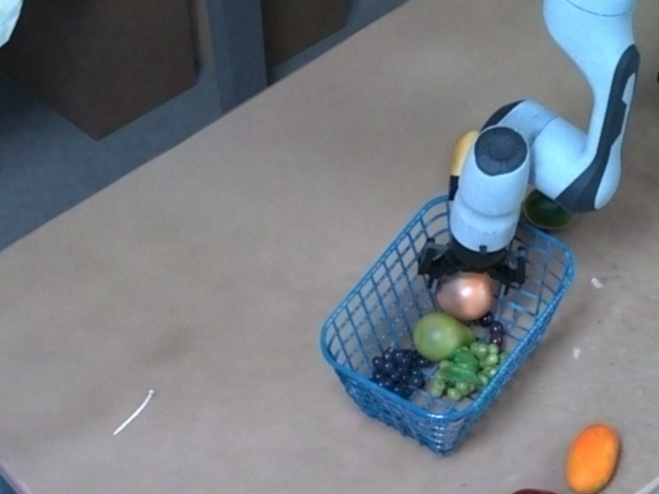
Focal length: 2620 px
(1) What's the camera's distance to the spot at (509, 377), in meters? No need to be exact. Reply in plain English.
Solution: From the viewpoint of this photo, the spot at (509, 377) is 3.6 m away.
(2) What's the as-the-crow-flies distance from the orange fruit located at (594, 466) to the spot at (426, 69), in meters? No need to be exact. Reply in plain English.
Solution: The vector from the orange fruit located at (594, 466) to the spot at (426, 69) has a length of 0.8 m.
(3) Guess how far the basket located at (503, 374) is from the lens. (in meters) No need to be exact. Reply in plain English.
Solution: From where the picture was taken, the basket located at (503, 374) is about 3.5 m away.
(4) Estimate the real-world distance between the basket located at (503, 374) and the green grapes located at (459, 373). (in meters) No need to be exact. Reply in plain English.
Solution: The direct distance between the basket located at (503, 374) and the green grapes located at (459, 373) works out to 0.1 m.
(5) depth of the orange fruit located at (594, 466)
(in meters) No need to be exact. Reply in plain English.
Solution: The scene depth at the orange fruit located at (594, 466) is 3.5 m.
